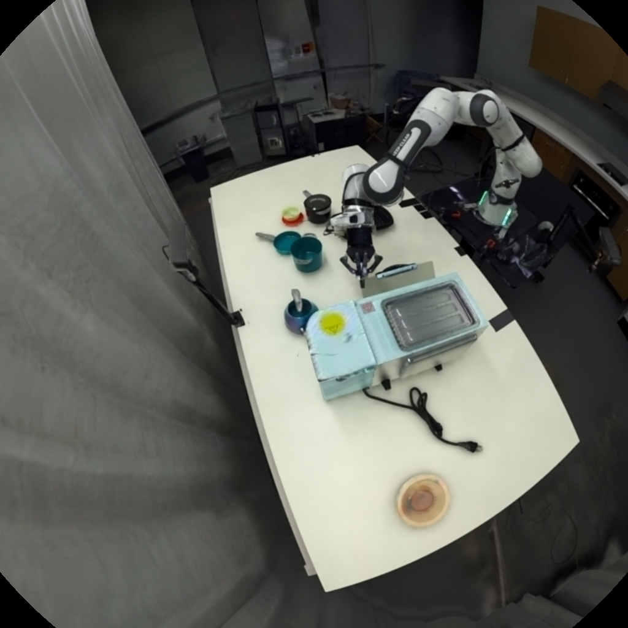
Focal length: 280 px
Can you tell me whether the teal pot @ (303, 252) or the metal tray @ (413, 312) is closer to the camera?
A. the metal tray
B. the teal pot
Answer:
A
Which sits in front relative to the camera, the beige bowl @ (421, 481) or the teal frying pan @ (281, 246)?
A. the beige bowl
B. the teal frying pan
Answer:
A
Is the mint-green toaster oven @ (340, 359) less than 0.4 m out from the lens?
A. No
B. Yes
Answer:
A
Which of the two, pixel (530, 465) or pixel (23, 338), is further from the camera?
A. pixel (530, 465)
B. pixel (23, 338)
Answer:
A
